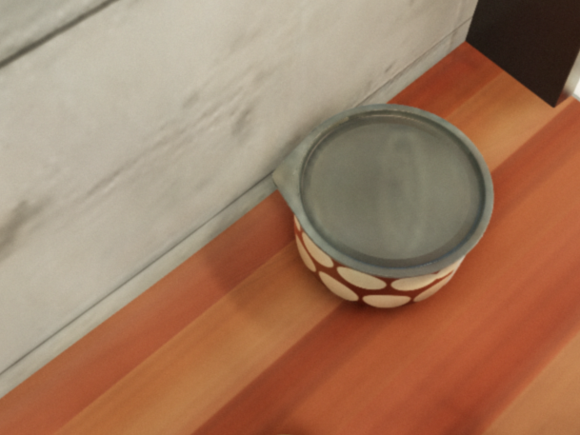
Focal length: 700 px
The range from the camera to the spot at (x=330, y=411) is 0.217 metres.
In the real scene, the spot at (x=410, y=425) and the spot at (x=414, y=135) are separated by 0.093 metres, point to point.
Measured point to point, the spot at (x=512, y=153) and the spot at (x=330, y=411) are 0.120 metres apart.
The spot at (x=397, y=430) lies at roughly 0.215 metres from the camera.
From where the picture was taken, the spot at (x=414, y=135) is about 0.232 metres away.
